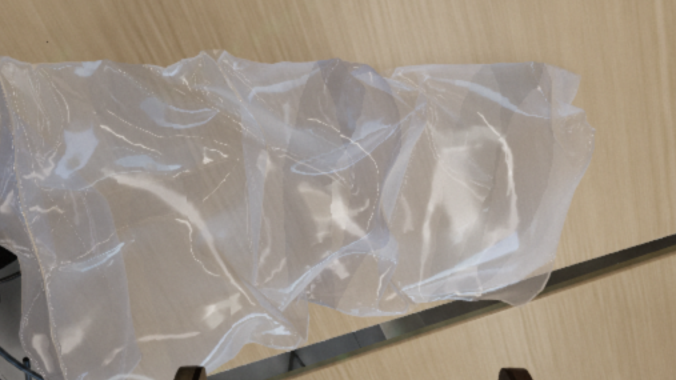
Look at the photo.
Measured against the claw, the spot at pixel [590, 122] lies right.
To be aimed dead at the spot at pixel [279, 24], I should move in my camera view up.
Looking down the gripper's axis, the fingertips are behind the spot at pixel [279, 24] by 17.2 cm.
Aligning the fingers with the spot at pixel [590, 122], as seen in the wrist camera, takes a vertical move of 4.2 cm up.
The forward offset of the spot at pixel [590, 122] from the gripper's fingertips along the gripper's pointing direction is 17.1 cm.
